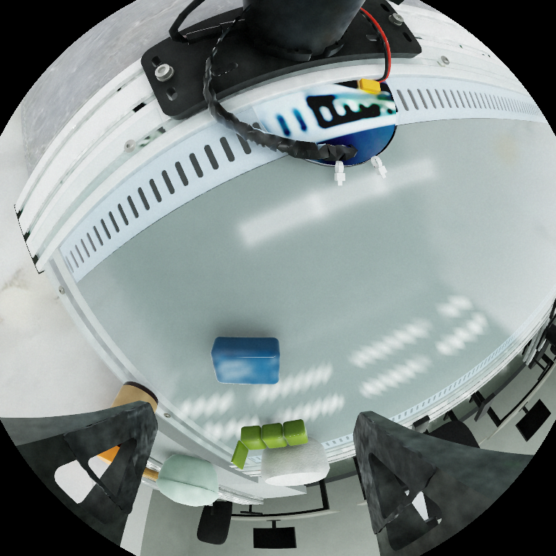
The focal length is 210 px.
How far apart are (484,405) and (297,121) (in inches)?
47.31

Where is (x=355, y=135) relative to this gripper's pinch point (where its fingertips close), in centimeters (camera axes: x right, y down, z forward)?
(6.1, -15.4, 3.7)

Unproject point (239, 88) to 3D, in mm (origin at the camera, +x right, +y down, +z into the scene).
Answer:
(-23, -115, 94)

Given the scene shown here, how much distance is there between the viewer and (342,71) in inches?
3.54

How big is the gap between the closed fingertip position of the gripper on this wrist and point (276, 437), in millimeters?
164

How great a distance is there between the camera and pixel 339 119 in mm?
107

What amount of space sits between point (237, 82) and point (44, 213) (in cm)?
20.3

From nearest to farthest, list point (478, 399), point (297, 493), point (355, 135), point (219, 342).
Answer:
point (355, 135) → point (219, 342) → point (297, 493) → point (478, 399)

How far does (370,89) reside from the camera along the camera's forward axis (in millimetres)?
94

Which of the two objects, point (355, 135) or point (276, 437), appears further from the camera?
point (276, 437)

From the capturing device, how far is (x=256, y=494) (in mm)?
478

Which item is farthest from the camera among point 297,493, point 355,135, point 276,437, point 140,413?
point 297,493

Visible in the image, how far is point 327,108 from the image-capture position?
4.09 inches

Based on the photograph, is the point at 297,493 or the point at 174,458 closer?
the point at 174,458

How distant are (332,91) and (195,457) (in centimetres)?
49.8

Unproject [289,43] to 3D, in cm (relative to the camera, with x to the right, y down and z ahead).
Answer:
(0.6, -12.8, 6.6)

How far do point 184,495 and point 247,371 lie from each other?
302 mm

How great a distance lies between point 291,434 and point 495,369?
0.436 metres

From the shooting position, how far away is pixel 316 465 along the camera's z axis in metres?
0.184

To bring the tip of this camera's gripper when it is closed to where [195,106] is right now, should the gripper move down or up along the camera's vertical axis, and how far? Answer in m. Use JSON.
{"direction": "up", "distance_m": 0.164}

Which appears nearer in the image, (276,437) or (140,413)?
(140,413)

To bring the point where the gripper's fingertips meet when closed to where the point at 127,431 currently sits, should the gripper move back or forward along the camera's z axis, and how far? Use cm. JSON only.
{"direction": "back", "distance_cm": 2.2}

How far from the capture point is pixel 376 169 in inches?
4.41

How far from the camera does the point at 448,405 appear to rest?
0.262 meters

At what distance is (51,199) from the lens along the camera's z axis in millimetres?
105

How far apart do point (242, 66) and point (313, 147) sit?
0.229 ft

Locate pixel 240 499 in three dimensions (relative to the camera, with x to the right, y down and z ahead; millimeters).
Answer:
(-123, 729, 431)
